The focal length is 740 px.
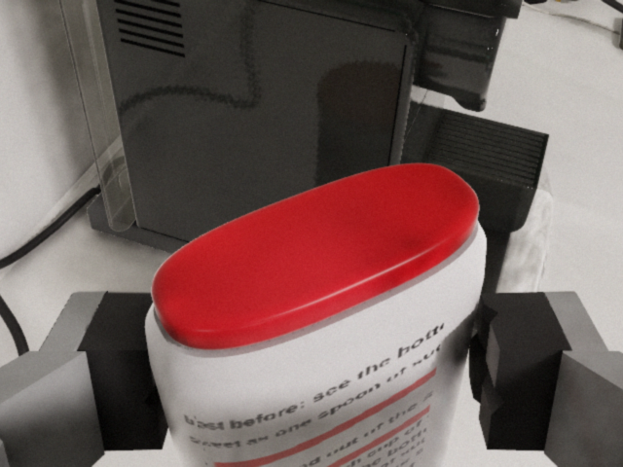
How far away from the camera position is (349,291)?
89 mm

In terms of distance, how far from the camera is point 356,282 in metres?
0.089

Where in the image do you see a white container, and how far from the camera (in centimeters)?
(330, 273), 8.9 centimeters

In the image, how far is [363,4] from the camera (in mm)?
381

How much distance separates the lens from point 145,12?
1.388ft

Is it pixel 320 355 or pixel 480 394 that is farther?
pixel 480 394

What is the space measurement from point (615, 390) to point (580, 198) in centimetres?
58.7

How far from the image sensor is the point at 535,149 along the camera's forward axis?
56.2cm

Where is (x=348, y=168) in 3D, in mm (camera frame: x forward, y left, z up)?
(449, -22, 39)

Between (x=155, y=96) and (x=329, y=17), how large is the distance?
0.452ft

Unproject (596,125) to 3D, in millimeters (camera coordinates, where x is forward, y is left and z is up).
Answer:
(716, -279, 106)

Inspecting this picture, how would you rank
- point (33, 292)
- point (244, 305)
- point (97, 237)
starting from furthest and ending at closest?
point (97, 237) → point (33, 292) → point (244, 305)

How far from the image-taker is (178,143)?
1.595 feet

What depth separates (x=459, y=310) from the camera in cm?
10.3

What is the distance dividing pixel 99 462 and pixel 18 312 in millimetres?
139

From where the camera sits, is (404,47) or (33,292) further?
(33,292)

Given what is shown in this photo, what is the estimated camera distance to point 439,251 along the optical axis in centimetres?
9.4

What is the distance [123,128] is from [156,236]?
3.92 inches
